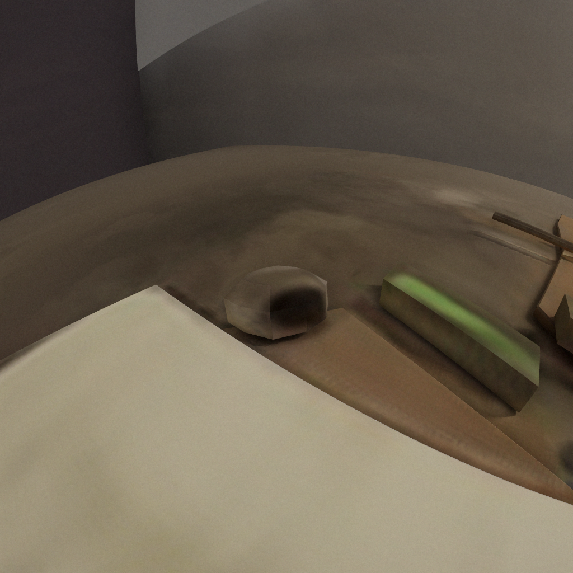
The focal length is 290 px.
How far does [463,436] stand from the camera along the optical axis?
5.6 cm

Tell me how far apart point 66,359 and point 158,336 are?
0.03 meters

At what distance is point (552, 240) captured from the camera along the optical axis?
0.442 ft

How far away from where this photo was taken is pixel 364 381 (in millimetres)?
75

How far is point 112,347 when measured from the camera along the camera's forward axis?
0.242 feet

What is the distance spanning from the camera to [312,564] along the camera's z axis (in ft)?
0.10

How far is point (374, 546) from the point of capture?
0.104 feet

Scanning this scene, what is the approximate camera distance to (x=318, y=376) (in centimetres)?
7.8

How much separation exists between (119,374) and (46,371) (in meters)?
0.03

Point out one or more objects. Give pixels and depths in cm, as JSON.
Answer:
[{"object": "green offcut", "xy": [432, 306], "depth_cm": 8.9}]

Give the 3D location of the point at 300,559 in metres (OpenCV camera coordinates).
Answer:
(0.002, 0.042, 0.031)

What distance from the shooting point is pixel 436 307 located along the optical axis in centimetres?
8.8

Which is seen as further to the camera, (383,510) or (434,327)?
(434,327)

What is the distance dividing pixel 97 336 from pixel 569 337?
0.16 meters

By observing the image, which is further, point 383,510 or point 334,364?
point 334,364

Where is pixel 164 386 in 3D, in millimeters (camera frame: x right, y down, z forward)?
(-29, 24, 63)

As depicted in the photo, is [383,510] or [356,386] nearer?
[383,510]

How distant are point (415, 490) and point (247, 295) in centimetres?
7.0
